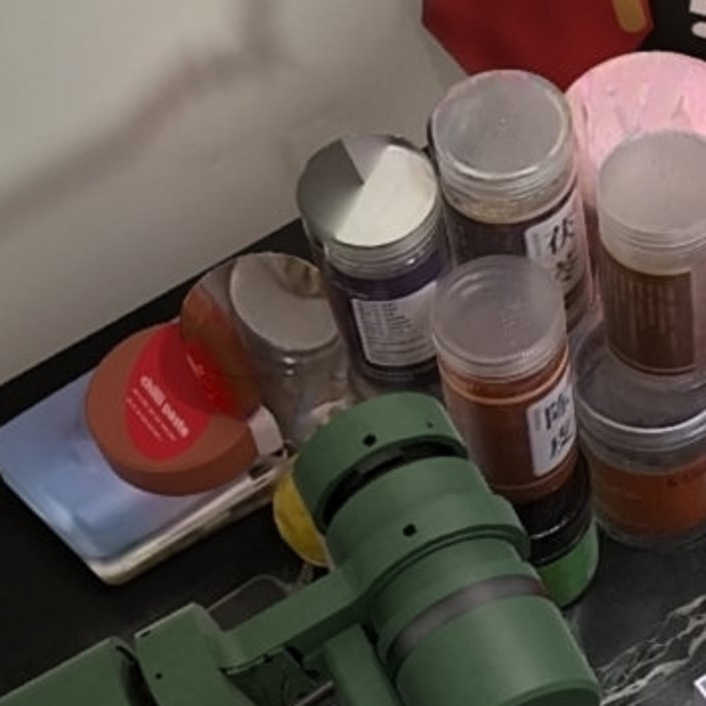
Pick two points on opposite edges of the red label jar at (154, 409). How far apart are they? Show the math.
Real size ≈ 9.4 cm
Opposite edges: (113, 349), (209, 490)
Apparent size = √((209 − 113)² + (490 − 349)²) = 171 px
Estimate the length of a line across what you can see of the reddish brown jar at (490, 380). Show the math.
Real size ≈ 5.8 cm
Opposite edges: (443, 386), (569, 372)
Apparent size = √((569 − 443)² + (386 − 372)²) = 127 px
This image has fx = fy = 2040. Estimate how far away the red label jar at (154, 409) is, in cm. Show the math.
Distance from the camera = focal length × real size / apparent size = 2040 × 9.4 / 171 = 112.1 cm
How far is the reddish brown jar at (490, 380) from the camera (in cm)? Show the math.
Distance from the camera = focal length × real size / apparent size = 2040 × 5.8 / 127 = 93.2 cm
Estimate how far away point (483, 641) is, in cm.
60.3
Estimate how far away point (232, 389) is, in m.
1.016
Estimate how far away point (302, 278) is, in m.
1.031
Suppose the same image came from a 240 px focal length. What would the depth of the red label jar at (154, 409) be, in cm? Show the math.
Distance from the camera = focal length × real size / apparent size = 240 × 9.4 / 171 = 13.2 cm
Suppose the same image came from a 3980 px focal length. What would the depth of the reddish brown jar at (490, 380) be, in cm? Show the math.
Distance from the camera = focal length × real size / apparent size = 3980 × 5.8 / 127 = 181.8 cm
